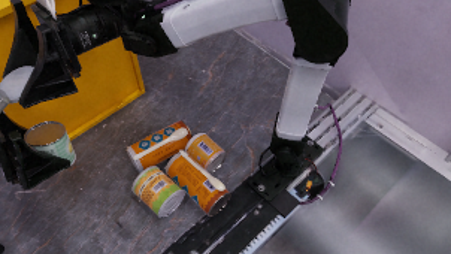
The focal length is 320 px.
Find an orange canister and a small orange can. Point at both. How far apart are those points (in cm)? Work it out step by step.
Orange canister: pixel (214, 199), depth ~ 66.1 cm
Small orange can: pixel (214, 159), depth ~ 72.1 cm
Offset across the image ~ 8.4 cm
Depth offset = 72.1 - 66.1 = 6.0 cm
Straight-line distance = sqrt(offset across the image**2 + depth offset**2) = sqrt(8.4**2 + 6.0**2) = 10.3 cm
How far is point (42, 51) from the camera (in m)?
0.43
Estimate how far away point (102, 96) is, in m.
0.80
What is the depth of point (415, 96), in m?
0.77
